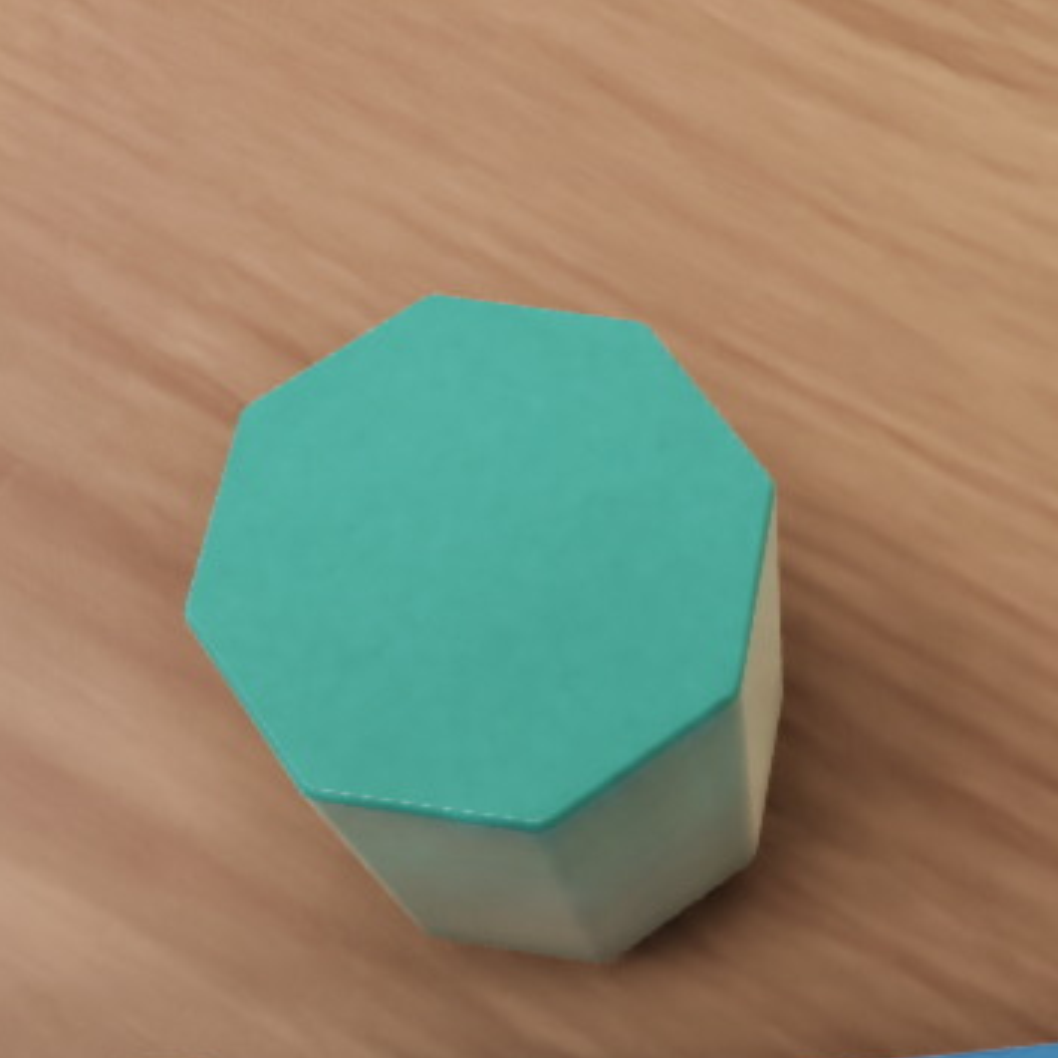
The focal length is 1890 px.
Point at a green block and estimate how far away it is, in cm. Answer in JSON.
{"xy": [569, 727], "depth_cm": 11.4}
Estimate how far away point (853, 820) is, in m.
0.155
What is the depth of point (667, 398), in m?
0.122
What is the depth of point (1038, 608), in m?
0.161
